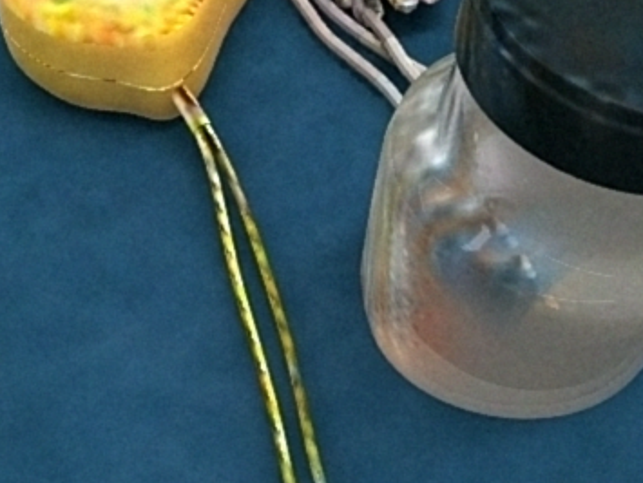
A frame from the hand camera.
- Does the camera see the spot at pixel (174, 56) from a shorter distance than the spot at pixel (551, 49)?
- No.
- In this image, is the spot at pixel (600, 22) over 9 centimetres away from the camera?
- Yes.
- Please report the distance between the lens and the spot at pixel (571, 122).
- 11.7 centimetres.
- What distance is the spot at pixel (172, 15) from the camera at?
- 20.7 centimetres.
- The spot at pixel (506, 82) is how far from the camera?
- 12.3 centimetres.
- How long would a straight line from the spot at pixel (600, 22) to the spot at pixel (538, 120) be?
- 2.0 centimetres.
